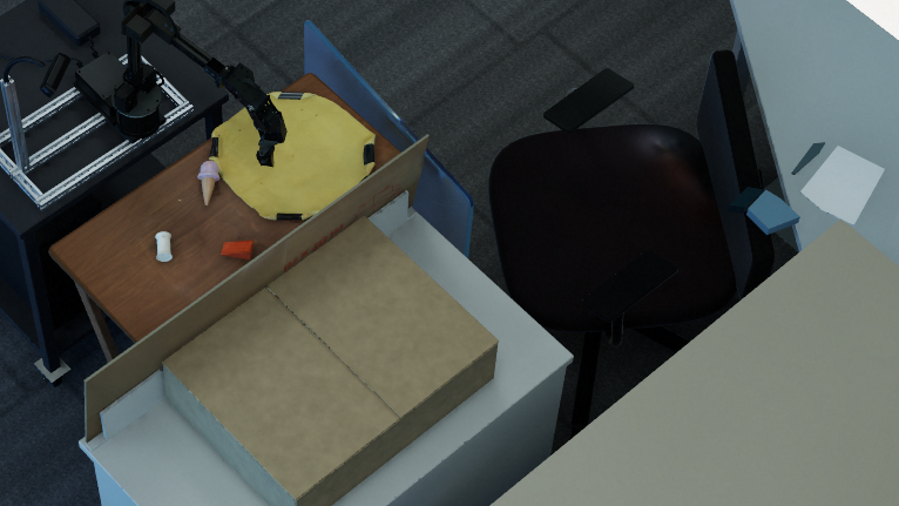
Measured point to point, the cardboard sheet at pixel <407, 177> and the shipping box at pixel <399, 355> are 1.3 ft apart.
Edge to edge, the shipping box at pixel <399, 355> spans 1.7 ft.
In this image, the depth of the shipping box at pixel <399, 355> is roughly 13.1 ft.
